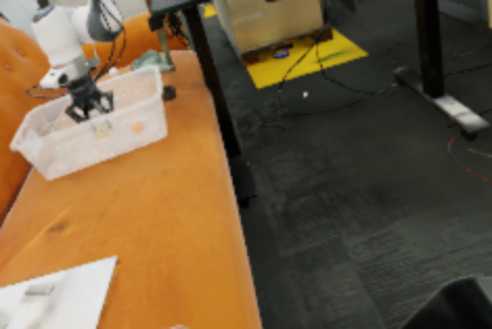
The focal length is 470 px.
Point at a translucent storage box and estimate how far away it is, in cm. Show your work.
Location: (80, 145)
Edge pixels: (21, 152), (161, 99)
Size in pixels = sqrt((161 - 21)^2 + (152 - 99)^2) = 150 px
Real size ≈ 36.8 cm
Depth = focal length * real size / size in pixels = 470 * 36.8 / 150 = 115.3 cm
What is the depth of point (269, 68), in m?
2.69
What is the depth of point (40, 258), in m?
0.96
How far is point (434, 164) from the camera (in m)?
1.56
